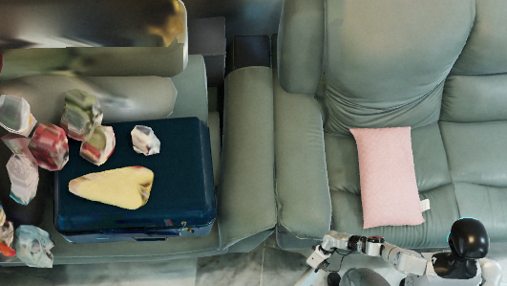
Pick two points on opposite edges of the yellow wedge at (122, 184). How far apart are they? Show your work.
Physical size ≈ 26.4 cm
Endpoints: (84, 175), (149, 191)
Size in pixels = √((149 - 84)² + (191 - 175)²) = 67 px
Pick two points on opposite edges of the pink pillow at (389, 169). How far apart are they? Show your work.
Physical size ≈ 42.5 cm
Endpoints: (384, 128), (397, 225)
Size in pixels = √((397 - 384)² + (225 - 128)²) = 98 px
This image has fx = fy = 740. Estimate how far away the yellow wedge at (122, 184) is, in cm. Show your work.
Depth = focal length · physical size / size in pixels = 740 · 26.4 / 67 = 291.6 cm
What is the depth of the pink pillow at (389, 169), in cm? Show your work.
Depth = focal length · physical size / size in pixels = 740 · 42.5 / 98 = 320.9 cm
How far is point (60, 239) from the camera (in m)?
3.189
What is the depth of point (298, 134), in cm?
311.3
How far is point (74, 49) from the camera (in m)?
2.814
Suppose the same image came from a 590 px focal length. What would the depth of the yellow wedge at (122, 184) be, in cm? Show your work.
Depth = focal length · physical size / size in pixels = 590 · 26.4 / 67 = 232.5 cm
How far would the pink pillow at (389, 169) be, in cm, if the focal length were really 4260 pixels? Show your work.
Depth = focal length · physical size / size in pixels = 4260 · 42.5 / 98 = 1847.4 cm
